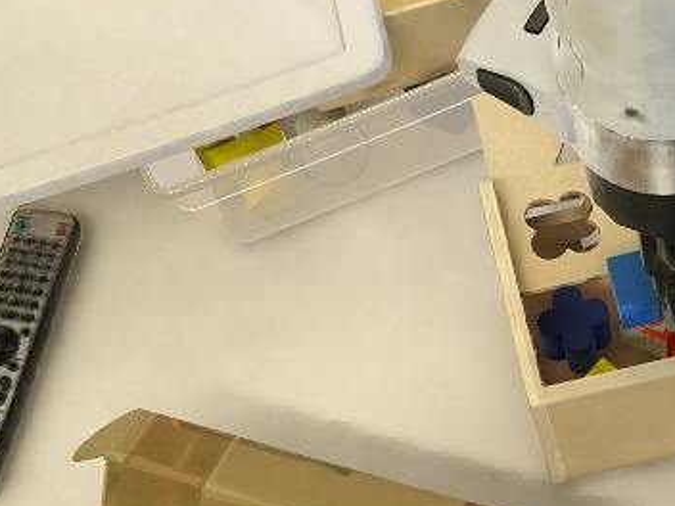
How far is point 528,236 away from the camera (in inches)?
32.31

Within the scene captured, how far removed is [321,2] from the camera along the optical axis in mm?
922

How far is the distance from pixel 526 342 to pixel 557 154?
0.121 m

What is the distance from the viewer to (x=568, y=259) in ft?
2.656

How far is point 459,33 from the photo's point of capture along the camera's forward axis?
0.945 metres

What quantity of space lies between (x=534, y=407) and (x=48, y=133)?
366 millimetres

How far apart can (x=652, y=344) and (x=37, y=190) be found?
0.390 meters

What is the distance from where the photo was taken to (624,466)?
2.898 ft

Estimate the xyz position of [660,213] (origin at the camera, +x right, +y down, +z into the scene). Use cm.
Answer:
(14.0, -1.7, 63.3)

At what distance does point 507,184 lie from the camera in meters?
0.837

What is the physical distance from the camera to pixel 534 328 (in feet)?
3.028

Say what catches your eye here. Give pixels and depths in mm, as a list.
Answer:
- blue block (578, 344): 870 mm
- white bin lid (112, 75): 943 mm

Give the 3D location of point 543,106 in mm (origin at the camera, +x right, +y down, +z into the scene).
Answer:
(85, -61, 606)

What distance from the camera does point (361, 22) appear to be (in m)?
0.902

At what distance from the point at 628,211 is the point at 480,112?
9.04 inches
